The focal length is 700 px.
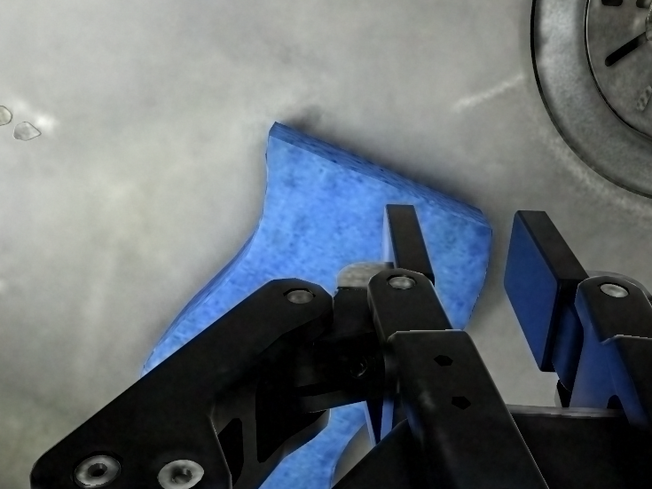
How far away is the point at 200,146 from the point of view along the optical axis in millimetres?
212

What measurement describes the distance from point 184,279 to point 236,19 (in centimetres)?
8.4

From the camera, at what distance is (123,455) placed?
8.4 cm

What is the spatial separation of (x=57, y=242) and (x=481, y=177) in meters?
0.136

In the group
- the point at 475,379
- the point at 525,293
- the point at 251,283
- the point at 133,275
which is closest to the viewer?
the point at 475,379

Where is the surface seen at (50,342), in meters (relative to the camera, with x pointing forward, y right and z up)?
(0.235, -0.093, -0.033)

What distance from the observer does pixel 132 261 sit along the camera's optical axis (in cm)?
22.5

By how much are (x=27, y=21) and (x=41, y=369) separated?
4.51 inches

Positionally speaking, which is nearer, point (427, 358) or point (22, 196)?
point (427, 358)

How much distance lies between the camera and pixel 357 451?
250 millimetres

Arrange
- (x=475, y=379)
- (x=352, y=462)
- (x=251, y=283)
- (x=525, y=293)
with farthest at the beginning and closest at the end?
1. (x=352, y=462)
2. (x=251, y=283)
3. (x=525, y=293)
4. (x=475, y=379)

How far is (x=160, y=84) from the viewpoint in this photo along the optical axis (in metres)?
0.206

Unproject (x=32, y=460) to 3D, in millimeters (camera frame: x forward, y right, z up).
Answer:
(245, -103, -76)

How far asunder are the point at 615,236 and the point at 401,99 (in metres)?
0.082

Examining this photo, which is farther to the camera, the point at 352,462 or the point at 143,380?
the point at 352,462

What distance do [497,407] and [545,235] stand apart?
7.3cm

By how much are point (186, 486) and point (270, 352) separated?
0.031 meters

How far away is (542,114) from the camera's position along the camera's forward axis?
0.211 metres

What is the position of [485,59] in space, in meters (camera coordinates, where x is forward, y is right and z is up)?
(0.204, 0.047, 0.054)

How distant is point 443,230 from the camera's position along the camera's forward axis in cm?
19.7

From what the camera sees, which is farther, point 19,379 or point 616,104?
point 19,379

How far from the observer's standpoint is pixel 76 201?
218 millimetres

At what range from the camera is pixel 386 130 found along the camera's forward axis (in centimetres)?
21.1
